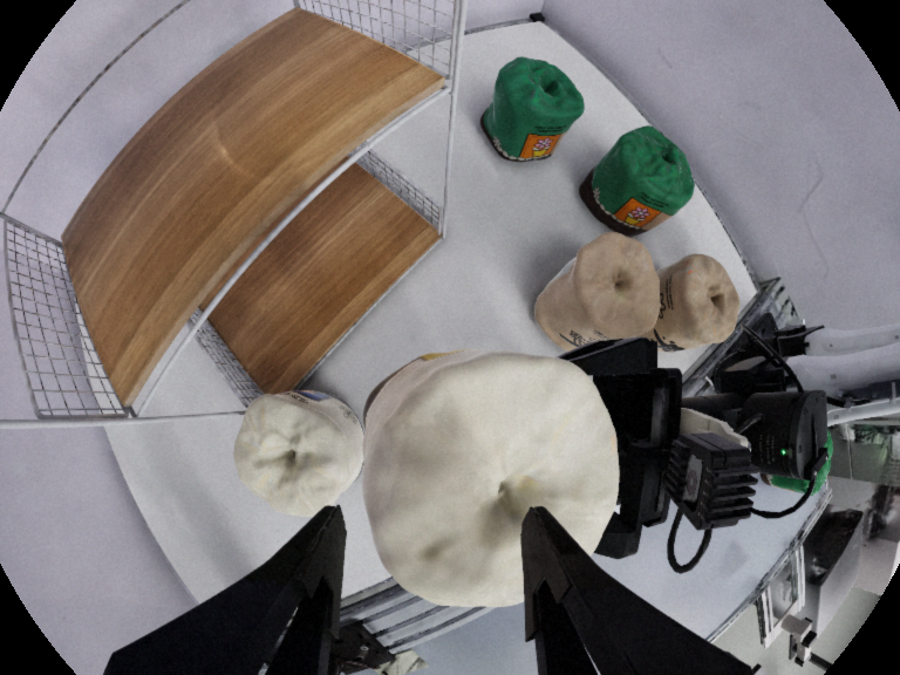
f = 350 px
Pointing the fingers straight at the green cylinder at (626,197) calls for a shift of 0.227 metres right and 0.104 metres up.
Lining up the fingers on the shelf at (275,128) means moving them 0.100 metres left and 0.139 metres up.
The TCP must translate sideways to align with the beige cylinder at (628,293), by 0.189 metres right.
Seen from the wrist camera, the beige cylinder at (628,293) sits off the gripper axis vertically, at 0.004 metres up.
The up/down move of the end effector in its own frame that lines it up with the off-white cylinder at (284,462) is 0.131 metres down.
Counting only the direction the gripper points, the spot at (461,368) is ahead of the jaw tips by 0.041 metres.
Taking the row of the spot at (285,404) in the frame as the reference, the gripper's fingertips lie below it.
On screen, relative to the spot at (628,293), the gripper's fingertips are lower.
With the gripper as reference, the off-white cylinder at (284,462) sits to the left.
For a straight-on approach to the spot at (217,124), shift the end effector 0.150 metres left and 0.154 metres up.
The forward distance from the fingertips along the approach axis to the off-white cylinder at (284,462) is 0.156 metres.
